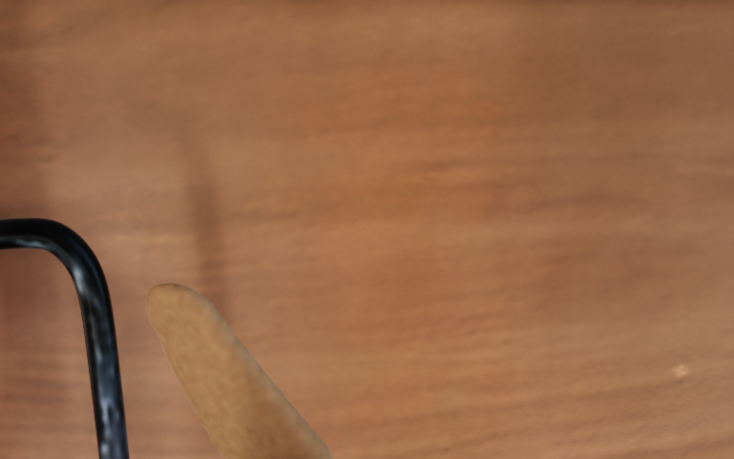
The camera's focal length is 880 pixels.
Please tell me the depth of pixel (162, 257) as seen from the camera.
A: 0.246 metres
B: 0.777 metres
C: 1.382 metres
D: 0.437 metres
A
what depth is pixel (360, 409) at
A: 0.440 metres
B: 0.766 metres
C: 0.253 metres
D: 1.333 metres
C
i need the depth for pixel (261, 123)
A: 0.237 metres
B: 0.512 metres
A
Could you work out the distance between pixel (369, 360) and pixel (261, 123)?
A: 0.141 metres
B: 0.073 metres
B
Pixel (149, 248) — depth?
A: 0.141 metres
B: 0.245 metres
B
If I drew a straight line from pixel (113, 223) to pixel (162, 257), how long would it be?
0.017 metres
